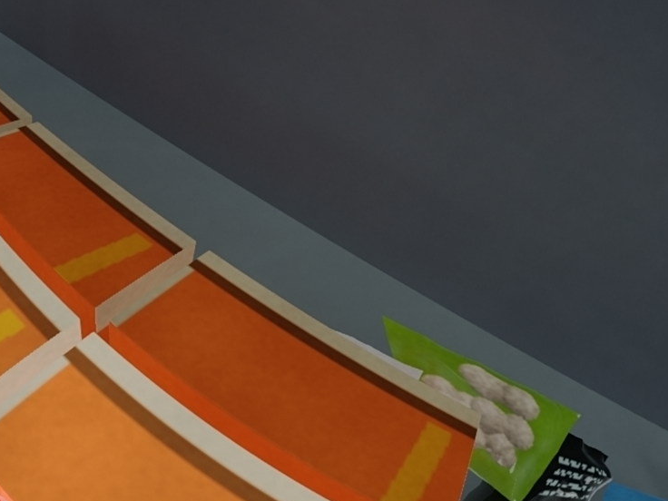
The estimated depth of pixel (41, 242) from the camera is 131 mm.
The scene depth at pixel (37, 233) is 133 mm.
Pixel (309, 319) is more remote from the camera than the orange box near (95, 476) by 66 mm.
Pixel (180, 496) appears at a camera distance of 90 mm.
